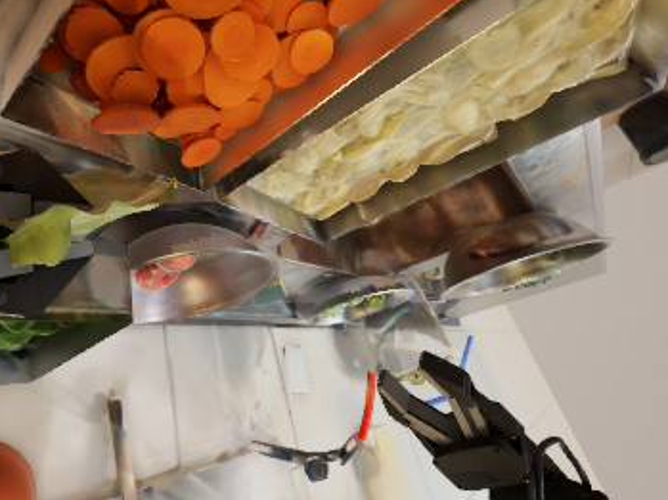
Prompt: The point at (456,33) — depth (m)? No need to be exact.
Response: 0.26 metres

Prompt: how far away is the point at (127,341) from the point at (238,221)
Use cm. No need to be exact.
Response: 30 centimetres

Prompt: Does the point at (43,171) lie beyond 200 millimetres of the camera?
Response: nope

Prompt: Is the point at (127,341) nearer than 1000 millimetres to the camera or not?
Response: yep

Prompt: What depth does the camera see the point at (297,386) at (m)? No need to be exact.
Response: 0.88 metres

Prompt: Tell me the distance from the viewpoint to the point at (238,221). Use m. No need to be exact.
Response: 0.49 metres

